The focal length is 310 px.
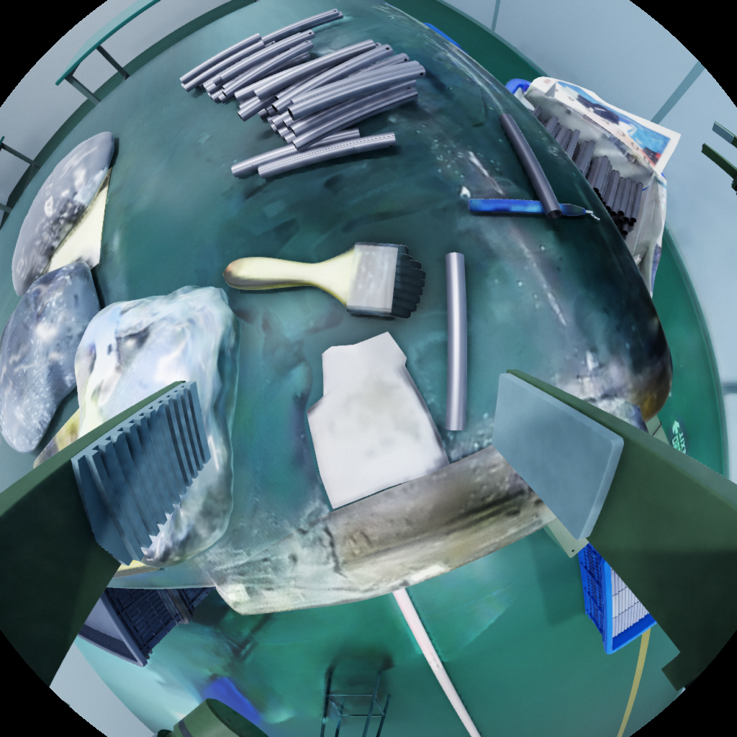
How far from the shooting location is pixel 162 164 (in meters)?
0.30

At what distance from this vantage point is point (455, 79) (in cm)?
25.5

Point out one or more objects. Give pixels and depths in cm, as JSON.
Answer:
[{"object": "brush", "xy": [396, 272], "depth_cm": 23.9}, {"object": "grey cylinder", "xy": [453, 315], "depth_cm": 23.0}]

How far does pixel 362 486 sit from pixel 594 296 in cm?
26.8

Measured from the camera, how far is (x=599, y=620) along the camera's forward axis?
2.377ft

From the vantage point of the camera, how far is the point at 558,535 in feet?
2.34

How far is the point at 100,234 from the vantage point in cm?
30.2

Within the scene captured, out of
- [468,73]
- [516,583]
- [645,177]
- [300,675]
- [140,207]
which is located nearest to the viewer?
[468,73]

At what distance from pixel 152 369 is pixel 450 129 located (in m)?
0.36

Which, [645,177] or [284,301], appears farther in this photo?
[645,177]

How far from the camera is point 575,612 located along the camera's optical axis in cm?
88.8

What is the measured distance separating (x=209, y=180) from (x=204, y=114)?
0.513 ft

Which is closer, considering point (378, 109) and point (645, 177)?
point (378, 109)

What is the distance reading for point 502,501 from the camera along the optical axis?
221 millimetres

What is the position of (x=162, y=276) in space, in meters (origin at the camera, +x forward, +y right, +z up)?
(0.282, -0.229, 0.103)

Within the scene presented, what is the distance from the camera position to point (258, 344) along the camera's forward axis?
26.3 cm

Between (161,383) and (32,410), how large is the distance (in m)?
0.33

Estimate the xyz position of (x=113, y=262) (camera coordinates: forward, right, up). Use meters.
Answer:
(0.297, -0.337, 0.140)
